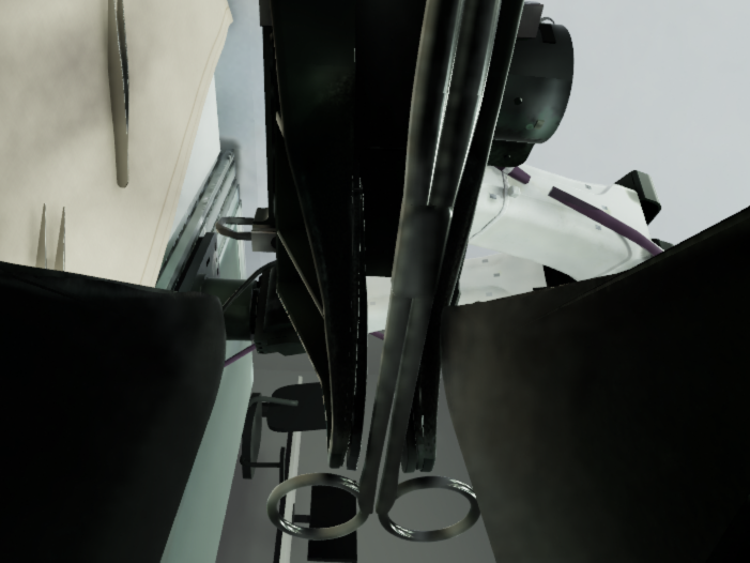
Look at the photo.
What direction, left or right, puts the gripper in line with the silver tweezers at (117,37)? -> left
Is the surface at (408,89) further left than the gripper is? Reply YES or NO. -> NO
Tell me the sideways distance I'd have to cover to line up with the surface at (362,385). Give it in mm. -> right by 7 millimeters
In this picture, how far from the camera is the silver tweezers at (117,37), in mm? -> approximately 305 millimeters
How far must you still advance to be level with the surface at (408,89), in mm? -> approximately 79 millimeters
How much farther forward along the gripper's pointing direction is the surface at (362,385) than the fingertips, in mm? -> approximately 9 millimeters
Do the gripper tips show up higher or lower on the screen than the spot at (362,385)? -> higher
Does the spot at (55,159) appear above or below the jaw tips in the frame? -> above
